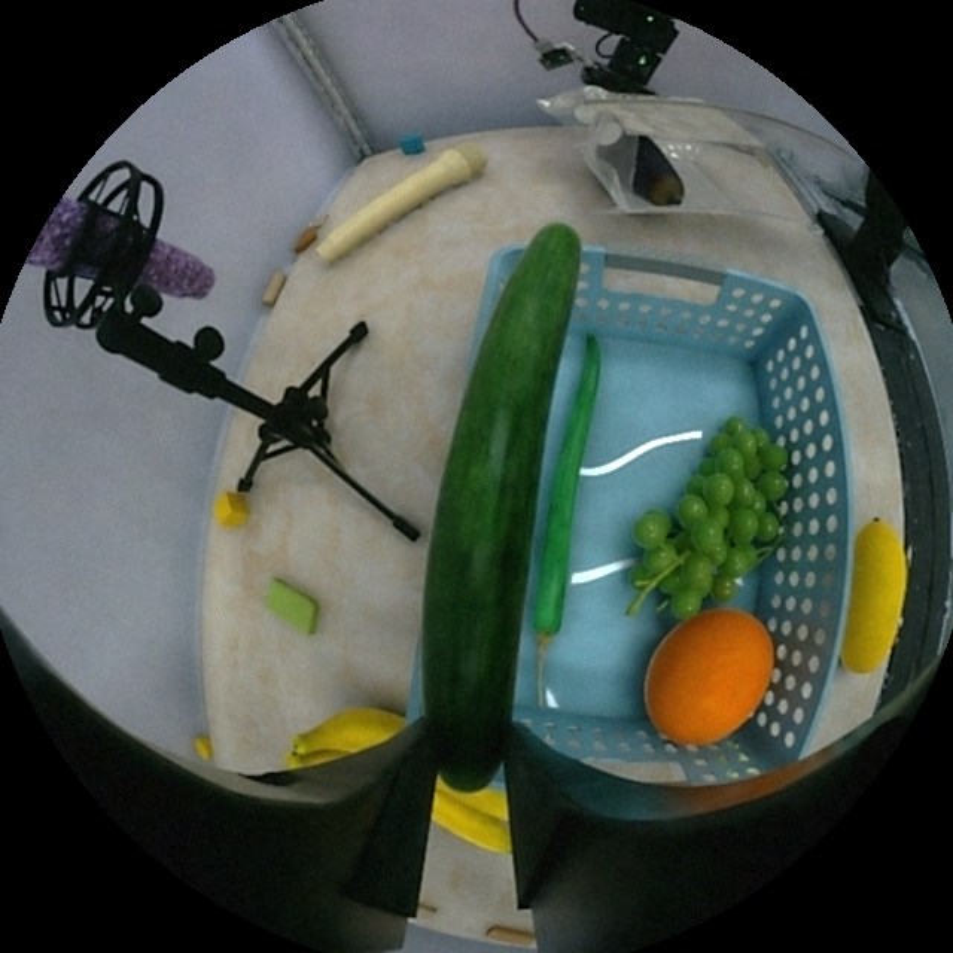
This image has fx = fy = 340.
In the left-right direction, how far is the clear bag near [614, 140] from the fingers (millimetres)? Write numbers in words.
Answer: one hundred twenty-three millimetres right
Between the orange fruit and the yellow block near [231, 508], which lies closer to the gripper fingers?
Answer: the orange fruit
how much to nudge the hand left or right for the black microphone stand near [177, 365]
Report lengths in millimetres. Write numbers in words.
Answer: one hundred forty-seven millimetres left
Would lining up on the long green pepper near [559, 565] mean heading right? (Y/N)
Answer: Y
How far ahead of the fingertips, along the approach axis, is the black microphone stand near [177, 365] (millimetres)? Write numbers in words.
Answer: sixty millimetres
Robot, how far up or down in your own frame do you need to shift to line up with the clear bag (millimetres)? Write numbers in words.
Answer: three hundred forty millimetres up
